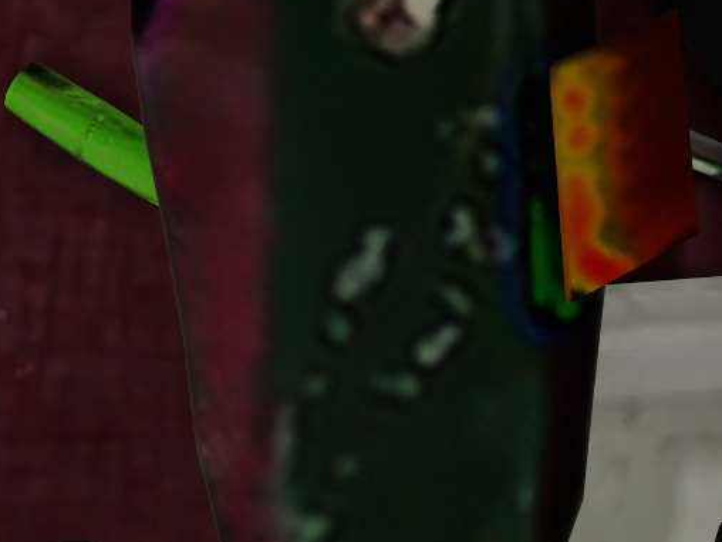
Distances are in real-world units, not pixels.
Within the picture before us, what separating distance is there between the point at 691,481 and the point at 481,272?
0.15m

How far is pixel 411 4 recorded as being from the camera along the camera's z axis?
0.12m

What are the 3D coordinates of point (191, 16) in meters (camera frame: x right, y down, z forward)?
(-0.018, -0.026, 0.118)

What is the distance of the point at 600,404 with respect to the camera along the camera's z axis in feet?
0.81

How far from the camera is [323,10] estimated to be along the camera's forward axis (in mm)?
118

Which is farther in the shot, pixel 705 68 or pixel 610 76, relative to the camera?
pixel 705 68

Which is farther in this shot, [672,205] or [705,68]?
[705,68]

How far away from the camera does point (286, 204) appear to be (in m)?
0.12

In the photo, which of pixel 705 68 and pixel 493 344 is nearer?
pixel 493 344

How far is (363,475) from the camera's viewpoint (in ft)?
0.37

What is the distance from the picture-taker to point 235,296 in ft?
0.38

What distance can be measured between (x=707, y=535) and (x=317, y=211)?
16.8 cm

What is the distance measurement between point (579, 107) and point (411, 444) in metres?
0.04

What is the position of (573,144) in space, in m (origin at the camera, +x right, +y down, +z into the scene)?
(0.022, -0.013, 0.114)

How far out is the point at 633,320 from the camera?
9.21 inches

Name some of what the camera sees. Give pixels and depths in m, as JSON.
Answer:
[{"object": "green utility cutter", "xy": [367, 201], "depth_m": 0.115}, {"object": "green pen", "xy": [78, 125], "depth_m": 0.244}]

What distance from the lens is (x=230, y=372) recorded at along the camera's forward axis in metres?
0.12
